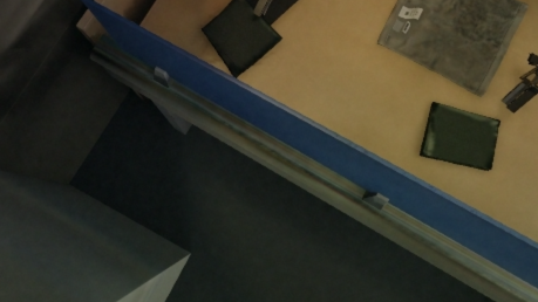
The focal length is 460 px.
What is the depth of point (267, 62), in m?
1.25
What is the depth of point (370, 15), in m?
1.26
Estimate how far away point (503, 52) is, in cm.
120.8
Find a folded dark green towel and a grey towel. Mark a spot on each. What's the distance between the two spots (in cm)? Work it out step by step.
Folded dark green towel: pixel (239, 53), depth ~ 124.4 cm
Grey towel: pixel (438, 19), depth ~ 124.2 cm
Offset across the image ~ 54.5 cm
Depth offset = 124.4 - 124.2 = 0.2 cm
Total distance = sqrt(offset across the image**2 + depth offset**2) = sqrt(54.5**2 + 0.2**2) = 54.5 cm
